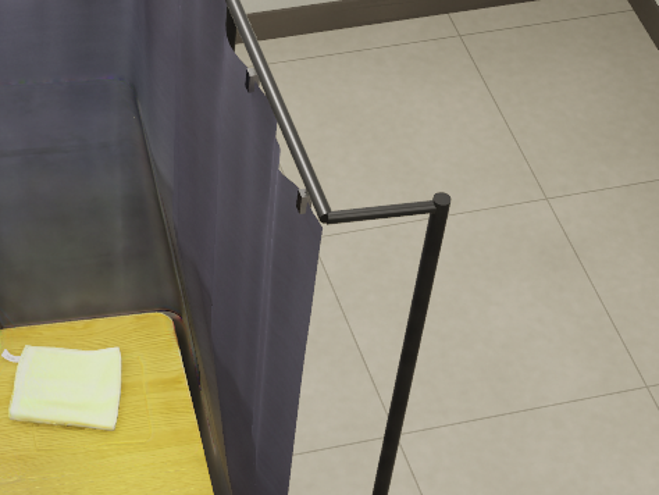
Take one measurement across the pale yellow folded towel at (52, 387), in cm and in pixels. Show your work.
Real span ≈ 18.6 cm
Opposite edges: (13, 386), (120, 389)
Span in the image = √((120 - 13)² + (389 - 386)²) = 107 px
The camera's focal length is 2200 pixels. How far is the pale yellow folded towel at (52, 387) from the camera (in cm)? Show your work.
Distance from the camera = focal length · real span / span in the image = 2200 · 18.6 / 107 = 382.4 cm
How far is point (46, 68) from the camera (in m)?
3.572
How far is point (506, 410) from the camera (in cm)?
486.5
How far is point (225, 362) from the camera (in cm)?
324.3
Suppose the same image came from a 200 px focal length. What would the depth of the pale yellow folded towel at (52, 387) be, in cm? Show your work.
Distance from the camera = focal length · real span / span in the image = 200 · 18.6 / 107 = 34.8 cm
